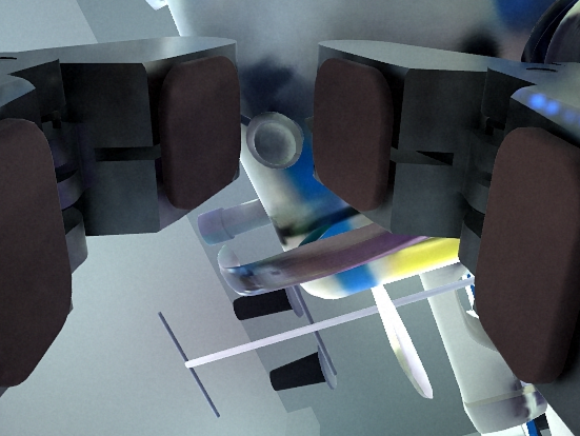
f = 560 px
1. camera to the point at <480, 106> distance pls
0.102 m, roughly.
2. Tell me the distance between the point at <480, 106> and the point at <479, 197>.
They're about 0.017 m apart.
3. Guess how far the point at <536, 206> is from the lens.
Approximately 0.065 m.
4. Is the point at <284, 233> nearer to the camera than the point at <479, 197>, or the other way round?
The point at <479, 197> is closest.
